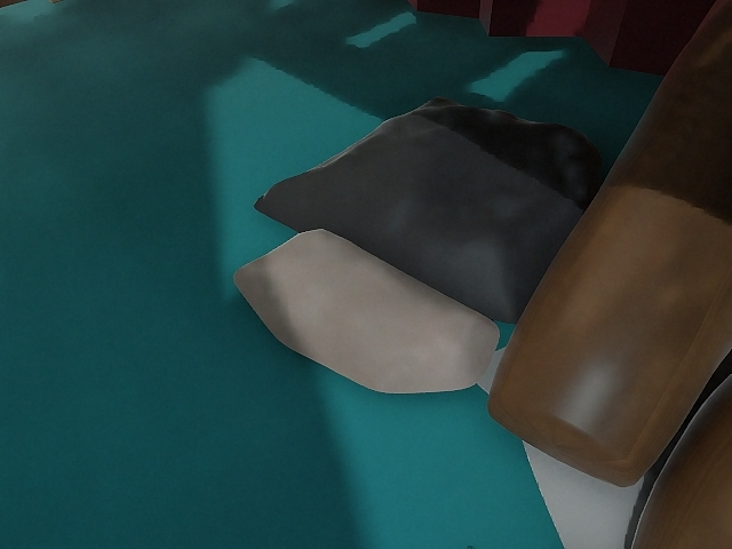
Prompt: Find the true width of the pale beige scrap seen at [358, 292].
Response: Probably around 4 centimetres.

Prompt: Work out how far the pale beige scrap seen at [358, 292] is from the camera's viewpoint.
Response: The pale beige scrap seen at [358, 292] sits about 17 centimetres away.

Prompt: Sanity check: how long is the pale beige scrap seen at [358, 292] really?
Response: Looks like 9 centimetres.

